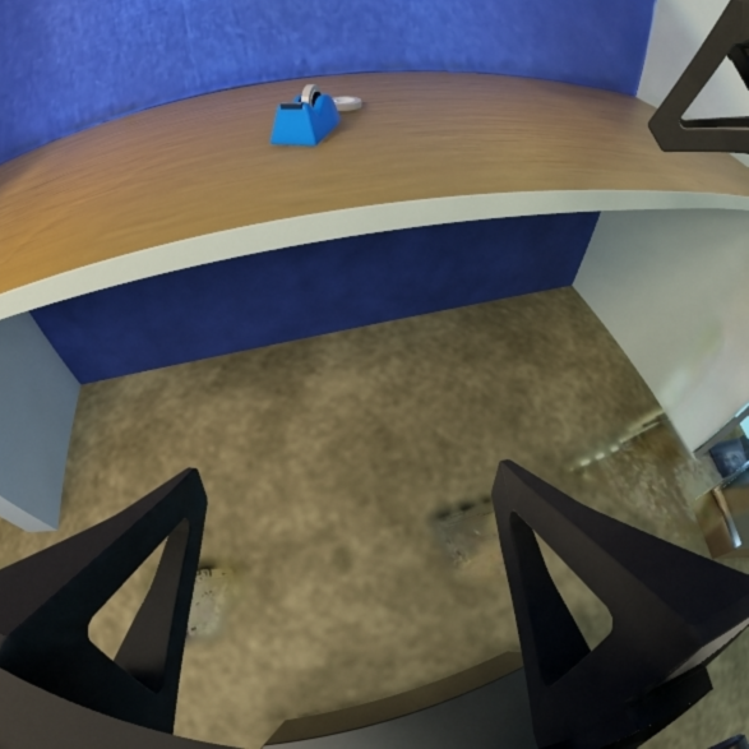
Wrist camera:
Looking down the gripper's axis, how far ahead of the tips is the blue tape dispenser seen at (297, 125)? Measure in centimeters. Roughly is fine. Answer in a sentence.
I'd say 39 centimetres.

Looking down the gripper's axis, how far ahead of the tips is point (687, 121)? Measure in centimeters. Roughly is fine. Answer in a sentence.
I'd say 8 centimetres.

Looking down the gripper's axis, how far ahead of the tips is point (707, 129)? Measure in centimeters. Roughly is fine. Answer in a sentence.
I'd say 5 centimetres.

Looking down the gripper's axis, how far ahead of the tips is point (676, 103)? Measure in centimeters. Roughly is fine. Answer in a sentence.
I'd say 5 centimetres.

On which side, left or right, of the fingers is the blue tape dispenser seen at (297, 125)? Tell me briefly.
Left, that's it.

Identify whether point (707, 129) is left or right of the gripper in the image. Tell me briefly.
Right, as far as I can tell.

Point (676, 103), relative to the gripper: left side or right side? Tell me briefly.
From what I can see, right.

